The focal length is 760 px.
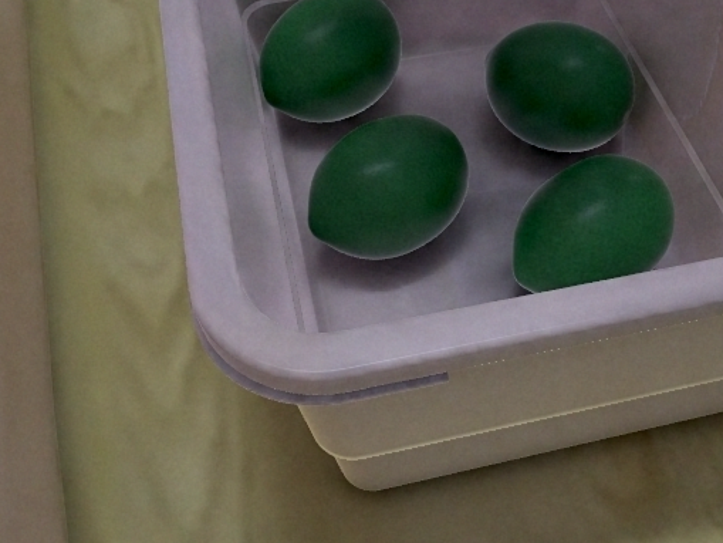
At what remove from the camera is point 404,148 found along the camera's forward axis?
0.990 feet

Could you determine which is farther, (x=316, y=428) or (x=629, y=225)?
(x=629, y=225)

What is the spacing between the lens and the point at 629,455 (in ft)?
0.93

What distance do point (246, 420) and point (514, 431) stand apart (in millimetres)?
108

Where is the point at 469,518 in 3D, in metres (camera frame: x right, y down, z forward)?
(0.040, 0.091, 0.273)

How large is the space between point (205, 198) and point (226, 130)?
38 millimetres

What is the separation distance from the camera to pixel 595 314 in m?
0.16

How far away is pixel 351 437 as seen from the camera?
0.724ft

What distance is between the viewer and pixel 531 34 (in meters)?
0.34

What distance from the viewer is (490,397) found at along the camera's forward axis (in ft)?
0.70

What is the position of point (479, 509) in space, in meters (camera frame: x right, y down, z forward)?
(0.044, 0.089, 0.275)

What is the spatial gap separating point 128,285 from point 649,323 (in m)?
0.25

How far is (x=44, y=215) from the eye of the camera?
36.9cm

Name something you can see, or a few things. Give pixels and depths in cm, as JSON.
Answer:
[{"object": "green lime", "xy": [405, 155], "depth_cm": 30.0}]

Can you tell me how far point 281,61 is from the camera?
35.1cm

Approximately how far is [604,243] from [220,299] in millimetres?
167

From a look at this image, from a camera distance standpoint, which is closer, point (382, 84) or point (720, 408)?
point (720, 408)

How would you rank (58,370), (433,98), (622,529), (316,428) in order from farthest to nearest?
(433,98) → (58,370) → (622,529) → (316,428)
